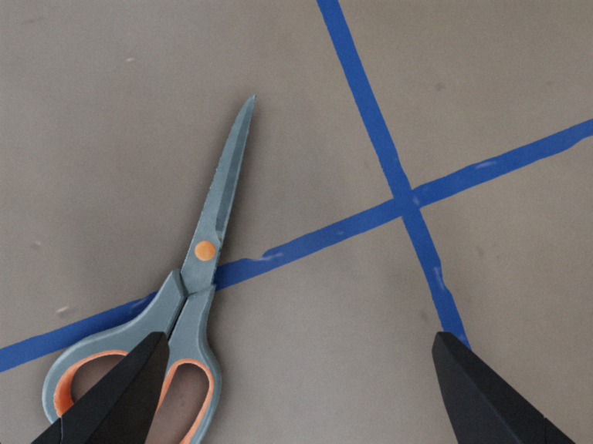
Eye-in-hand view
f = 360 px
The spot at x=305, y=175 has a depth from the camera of 18.9 cm.
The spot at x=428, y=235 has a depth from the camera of 19.1 cm.
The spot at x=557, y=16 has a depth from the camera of 19.4 cm.
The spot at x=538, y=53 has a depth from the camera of 19.4 cm.
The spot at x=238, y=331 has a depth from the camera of 18.8 cm.
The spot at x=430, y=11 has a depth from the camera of 19.1 cm.
